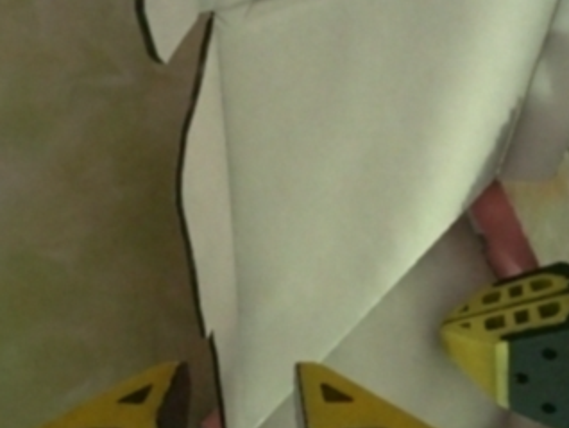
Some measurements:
[request] Pixel (365, 332) — depth in millimetres?
[reply] 225 millimeters
[request] Please give distance of pixel (365, 332) from pixel (424, 6). (Unit: millimetres)
[reply] 153 millimeters
[request] Checking: how far is pixel (102, 165) from my camera right now in millimetres?
[reply] 166 millimeters
[request] Is the separation between pixel (97, 319) and the camera under 250 millimeters?
[reply] Yep
[request] Range to pixel (424, 6) in millimetres?
[reply] 114 millimeters
[request] How far apart are pixel (99, 360) and pixel (102, 165) in real space, point to point in millimetres?
[reply] 66 millimeters
[request] What's the range from the camera to pixel (314, 357) in millimetres?
[reply] 165 millimeters
